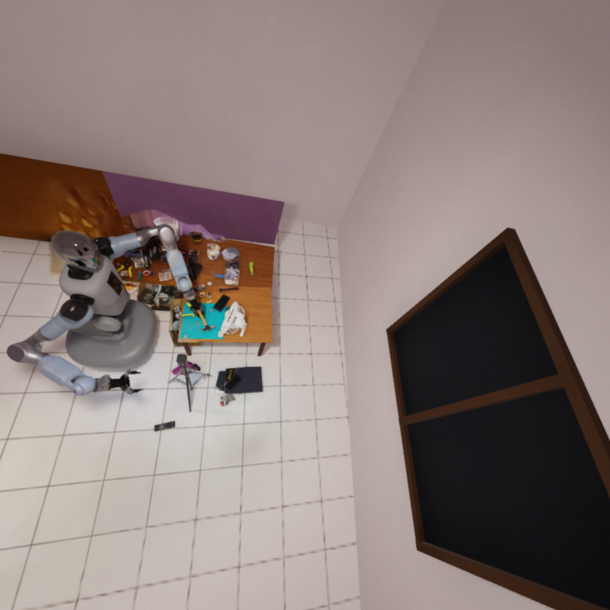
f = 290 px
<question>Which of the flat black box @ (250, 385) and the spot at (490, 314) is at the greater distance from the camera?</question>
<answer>The flat black box @ (250, 385).</answer>
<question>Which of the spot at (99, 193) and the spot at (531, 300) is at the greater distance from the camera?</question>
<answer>The spot at (99, 193).</answer>
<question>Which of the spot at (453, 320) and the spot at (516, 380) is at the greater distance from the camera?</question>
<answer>The spot at (453, 320).</answer>
